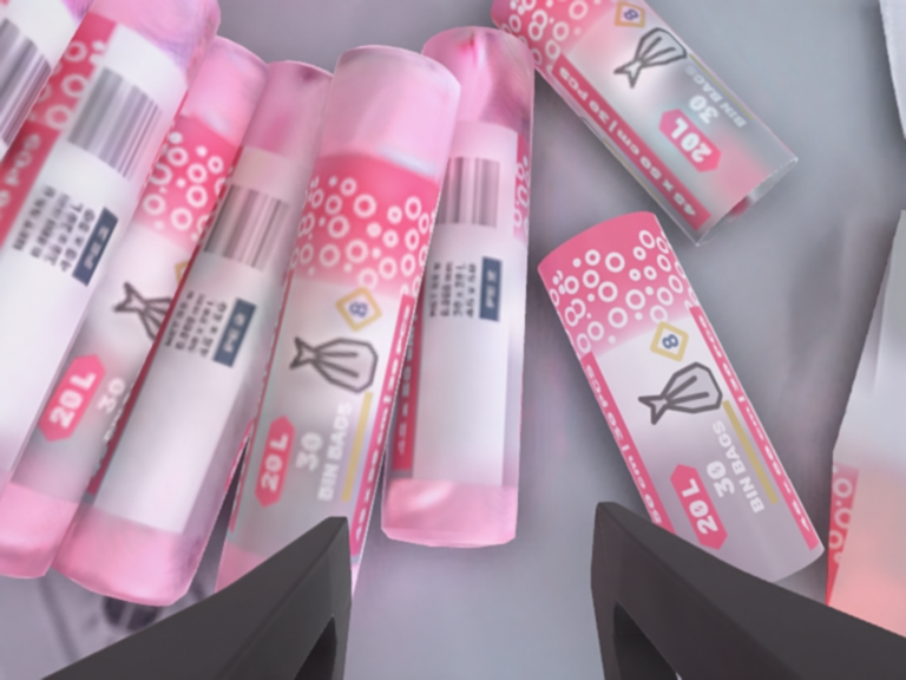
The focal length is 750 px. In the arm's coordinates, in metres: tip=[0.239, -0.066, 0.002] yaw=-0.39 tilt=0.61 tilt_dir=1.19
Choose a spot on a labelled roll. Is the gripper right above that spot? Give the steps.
Labelled roll: pixel (463, 281)
Spot straight below the gripper: (466, 542)
Gap right in the image ≈ -0.001 m
Gap up in the image ≈ 0.055 m
Image right, in the arm's axes = (cos(yaw), sin(yaw)) = (cos(-0.39), sin(-0.39)) = (0.925, -0.380)
Image up, in the arm's axes = (-sin(yaw), cos(yaw)) = (0.380, 0.925)
Move = gap right × image right + gap up × image up = -0.001 × (0.925, -0.380) + 0.055 × (0.380, 0.925) = (0.020, 0.051) m
Goal = tip + move = (0.239, -0.066) + (0.020, 0.051) = (0.259, -0.015) m
Length of the move = √(0.020² + 0.051²) = 0.055 m
Lined up (within 0.02 m)? 0.055 ≥ 0.02, so no
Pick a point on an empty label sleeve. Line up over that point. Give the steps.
Empty label sleeve: pixel (632, 80)
Spot straight below the gripper: (466, 542)
Gap right in the image ≈ 0.039 m
Gap up in the image ≈ 0.103 m
Image right, in the arm's axes = (cos(yaw), sin(yaw)) = (cos(-0.39), sin(-0.39)) = (0.925, -0.380)
Image up, in the arm's axes = (-sin(yaw), cos(yaw)) = (0.380, 0.925)
Move = gap right × image right + gap up × image up = 0.039 × (0.925, -0.380) + 0.103 × (0.380, 0.925) = (0.075, 0.080) m
Goal = tip + move = (0.239, -0.066) + (0.075, 0.080) = (0.314, 0.014) m
Length of the move = √(0.075² + 0.080²) = 0.110 m
Lined up to begin with (within 0.02 m)? 0.110 ≥ 0.02, so no
